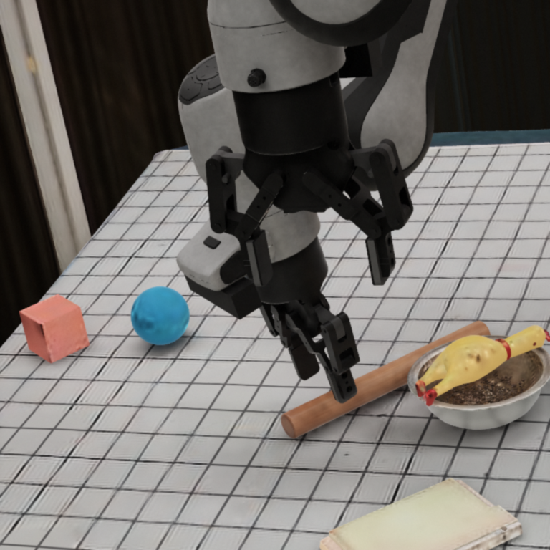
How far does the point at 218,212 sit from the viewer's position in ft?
4.001

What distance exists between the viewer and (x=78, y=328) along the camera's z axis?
182.9 cm

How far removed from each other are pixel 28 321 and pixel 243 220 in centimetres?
66.5

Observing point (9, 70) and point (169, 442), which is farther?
point (9, 70)

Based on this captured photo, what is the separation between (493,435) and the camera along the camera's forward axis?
1547mm

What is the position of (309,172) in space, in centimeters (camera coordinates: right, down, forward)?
(2.4, -7.1, 117.0)

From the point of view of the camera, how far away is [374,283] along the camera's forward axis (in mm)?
1202

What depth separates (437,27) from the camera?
1.399 m

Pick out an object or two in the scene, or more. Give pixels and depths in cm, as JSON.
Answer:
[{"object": "salmon-red cube", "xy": [50, 328], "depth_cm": 180.8}, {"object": "yellow rubber chicken", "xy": [461, 354], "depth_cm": 154.3}, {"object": "blue ball", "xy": [162, 317], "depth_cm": 177.8}]

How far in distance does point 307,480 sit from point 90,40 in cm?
101.3

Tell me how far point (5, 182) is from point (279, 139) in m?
1.261

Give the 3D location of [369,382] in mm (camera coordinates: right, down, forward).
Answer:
(92, 104, 1623)

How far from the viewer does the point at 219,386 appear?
67.53 inches

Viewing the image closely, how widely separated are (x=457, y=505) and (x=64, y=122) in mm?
1113

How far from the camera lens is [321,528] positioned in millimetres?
1461

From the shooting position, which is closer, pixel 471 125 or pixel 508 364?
pixel 508 364

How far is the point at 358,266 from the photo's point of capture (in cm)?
190.8
